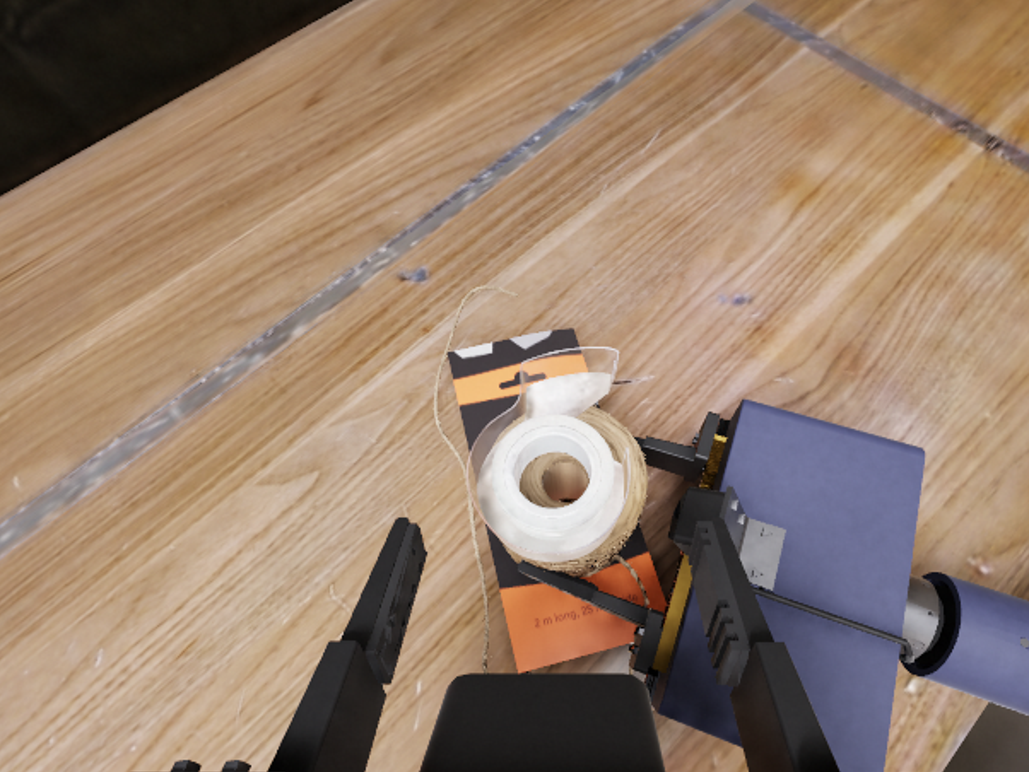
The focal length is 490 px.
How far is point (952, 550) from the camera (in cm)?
29.4
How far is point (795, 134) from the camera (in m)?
0.407
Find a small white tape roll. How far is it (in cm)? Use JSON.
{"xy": [529, 535], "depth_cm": 18.6}
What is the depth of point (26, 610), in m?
0.284
